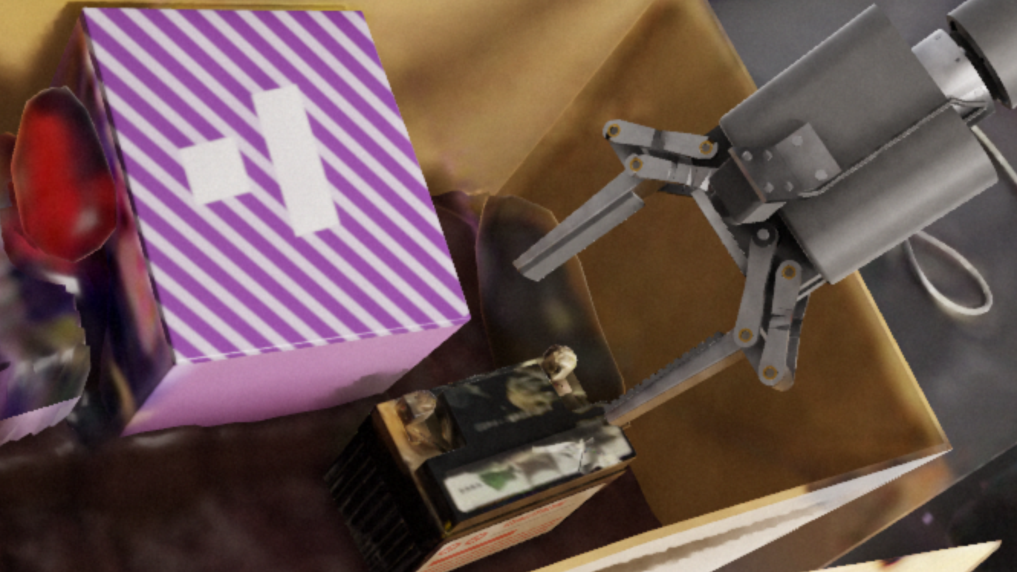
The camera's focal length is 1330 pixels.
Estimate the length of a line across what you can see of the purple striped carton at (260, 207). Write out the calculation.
Physical size ≈ 18.5 cm
Edge pixels: (228, 9), (294, 412)
Apparent size = sqrt((294 - 228)^2 + (412 - 9)^2) = 408 px
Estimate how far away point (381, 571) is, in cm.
64.9
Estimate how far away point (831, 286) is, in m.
0.686
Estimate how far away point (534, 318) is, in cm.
73.2
